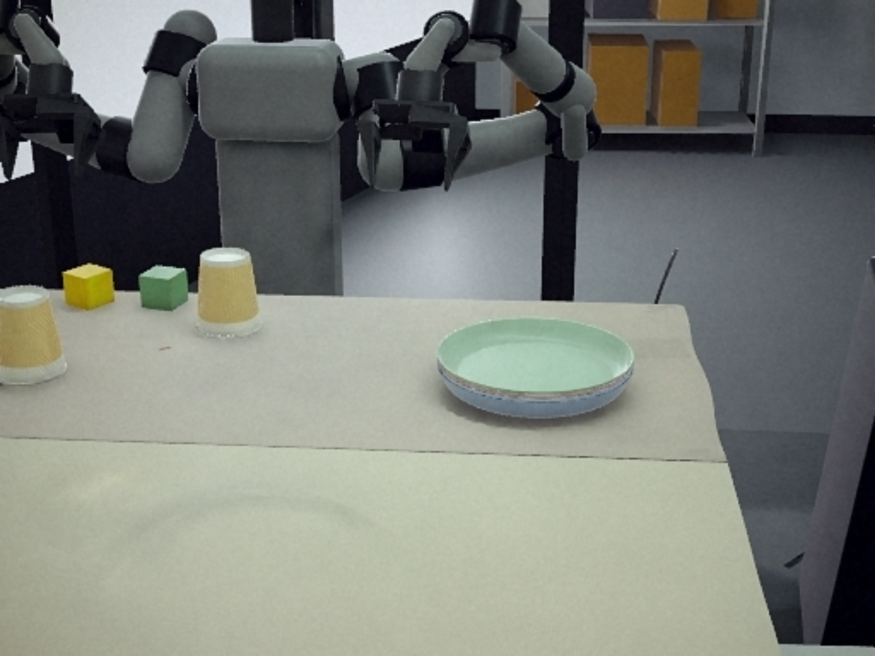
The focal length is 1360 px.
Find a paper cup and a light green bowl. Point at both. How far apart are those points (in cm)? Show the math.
Paper cup: at (217, 275), depth ~ 141.8 cm
Light green bowl: at (467, 349), depth ~ 136.1 cm
Gap across the image ~ 27.0 cm
Depth gap = 141.8 - 136.1 = 5.7 cm
Distance = sqrt(gap across the image**2 + depth gap**2) = sqrt(27.0**2 + 5.7**2) = 27.6 cm
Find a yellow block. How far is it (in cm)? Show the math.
Pixel: (77, 284)
Edge pixels: (65, 289), (112, 284)
Size in the image = sqrt((112 - 65)**2 + (289 - 284)**2) = 47 px
Actual size ~ 5.2 cm
Depth = focal length * actual size / size in the image = 1360 * 5.2 / 47 = 150.5 cm
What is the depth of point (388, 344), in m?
1.42
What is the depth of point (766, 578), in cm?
245.9
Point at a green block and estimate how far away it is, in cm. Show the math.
Pixel: (154, 287)
Edge pixels: (140, 288), (187, 288)
Size in the image = 187 - 140 = 47 px
Actual size ~ 5.3 cm
Depth = focal length * actual size / size in the image = 1360 * 5.3 / 47 = 153.4 cm
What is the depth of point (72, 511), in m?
1.09
